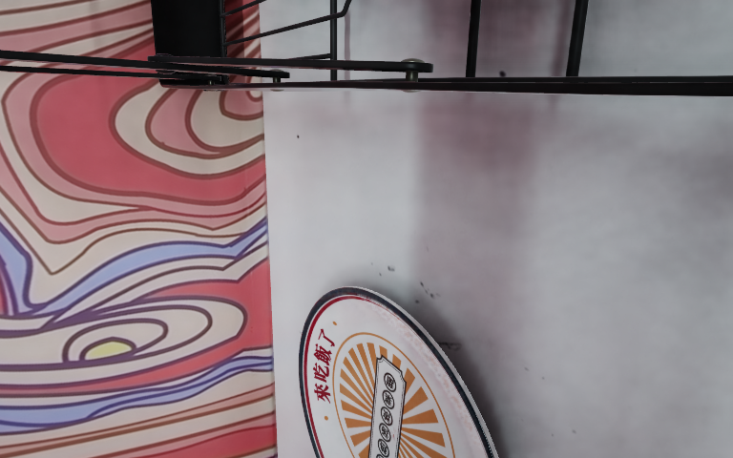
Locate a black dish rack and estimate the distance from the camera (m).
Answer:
(176, 58), 0.166 m

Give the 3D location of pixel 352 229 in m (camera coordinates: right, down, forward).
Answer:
(-0.009, 0.000, 0.275)

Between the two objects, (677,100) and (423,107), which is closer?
(677,100)

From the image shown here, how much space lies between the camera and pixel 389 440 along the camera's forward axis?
264 mm

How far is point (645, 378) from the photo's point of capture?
0.486ft

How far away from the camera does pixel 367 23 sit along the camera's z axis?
235 millimetres

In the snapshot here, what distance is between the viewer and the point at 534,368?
0.183 meters

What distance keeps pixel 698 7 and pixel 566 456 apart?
0.531 feet

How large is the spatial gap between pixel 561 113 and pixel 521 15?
4.0 centimetres

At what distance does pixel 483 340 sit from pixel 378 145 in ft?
0.376

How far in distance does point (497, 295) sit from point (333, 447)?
19.0 centimetres

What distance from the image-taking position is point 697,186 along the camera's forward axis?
12.9cm

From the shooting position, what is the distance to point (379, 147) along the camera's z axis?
0.795 feet

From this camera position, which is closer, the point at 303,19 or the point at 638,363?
the point at 638,363

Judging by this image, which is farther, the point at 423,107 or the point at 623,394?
the point at 423,107

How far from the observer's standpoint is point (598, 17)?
0.470 feet

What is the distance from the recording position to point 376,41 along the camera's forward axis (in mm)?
231

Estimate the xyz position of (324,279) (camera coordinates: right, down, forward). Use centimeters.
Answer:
(-3.0, 3.5, 31.3)
